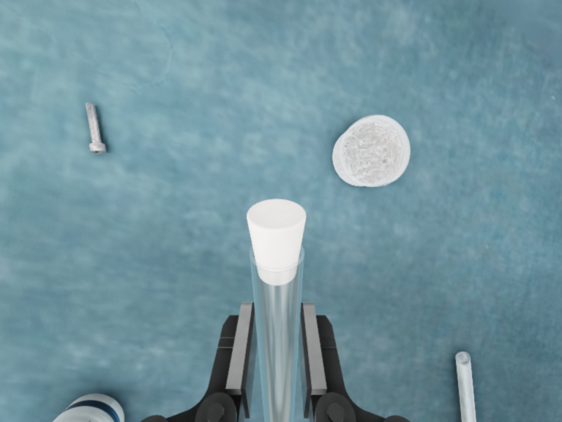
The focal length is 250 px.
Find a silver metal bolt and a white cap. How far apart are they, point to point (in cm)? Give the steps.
Silver metal bolt: pixel (99, 147), depth: about 21.4 cm
White cap: pixel (287, 227), depth: about 7.6 cm
Offset in the image plane: about 16.9 cm
Depth offset = 21.4 - 7.6 = 13.8 cm
Straight-line distance = sqrt(offset in the image plane^2 + depth offset^2) = sqrt(16.9^2 + 13.8^2) = 21.8 cm
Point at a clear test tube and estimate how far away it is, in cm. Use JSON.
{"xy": [282, 294], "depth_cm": 9.0}
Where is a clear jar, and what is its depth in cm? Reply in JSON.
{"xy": [336, 156], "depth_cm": 23.5}
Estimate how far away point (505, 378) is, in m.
0.286
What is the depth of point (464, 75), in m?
0.262
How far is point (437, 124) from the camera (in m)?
0.261
